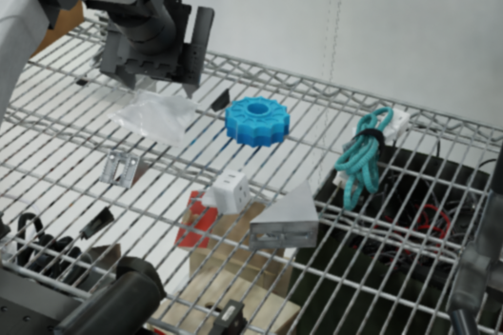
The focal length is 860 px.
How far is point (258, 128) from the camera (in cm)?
107.9
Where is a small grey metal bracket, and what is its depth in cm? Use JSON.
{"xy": [130, 168], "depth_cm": 101.3}
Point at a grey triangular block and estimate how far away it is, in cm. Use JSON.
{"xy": [278, 232], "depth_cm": 92.4}
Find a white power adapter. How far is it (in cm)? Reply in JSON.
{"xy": [230, 199], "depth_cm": 96.8}
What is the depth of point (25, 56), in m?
0.61
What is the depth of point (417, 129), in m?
1.16
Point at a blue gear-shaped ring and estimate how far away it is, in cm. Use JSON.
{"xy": [241, 124], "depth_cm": 108.2}
